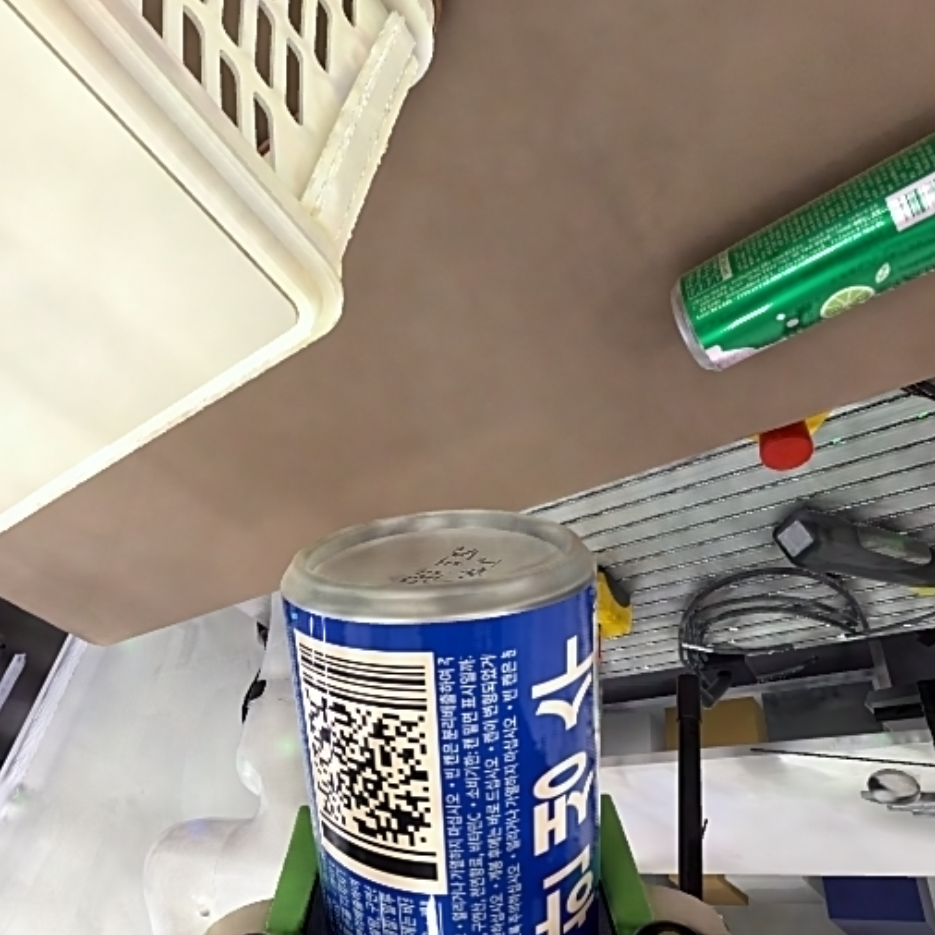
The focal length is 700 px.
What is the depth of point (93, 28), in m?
0.14
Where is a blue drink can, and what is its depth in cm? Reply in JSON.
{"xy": [442, 913], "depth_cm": 10.6}
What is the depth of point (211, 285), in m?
0.17
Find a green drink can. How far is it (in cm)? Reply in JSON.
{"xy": [795, 257], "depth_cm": 31.3}
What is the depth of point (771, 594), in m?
0.79
